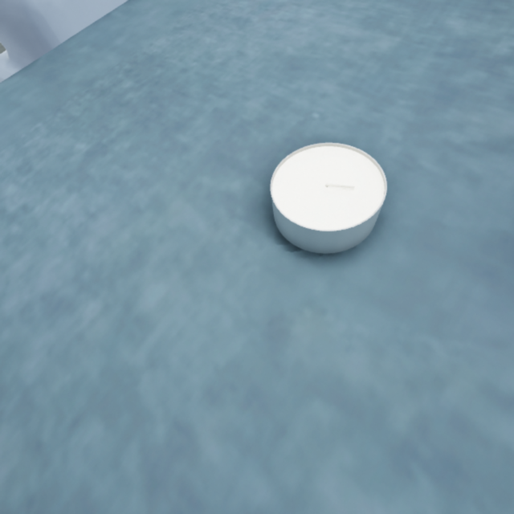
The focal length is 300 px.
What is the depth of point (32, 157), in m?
0.152
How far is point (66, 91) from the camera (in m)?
0.177
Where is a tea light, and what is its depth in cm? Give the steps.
Pixel: (328, 220)
Opposite edges: (271, 198), (384, 198)
Size in the image = 384 - 271 = 113 px
Actual size ≈ 3.7 cm
Distance = focal length × actual size / size in the image = 300 × 3.7 / 113 = 9.8 cm
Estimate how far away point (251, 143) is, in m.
0.135
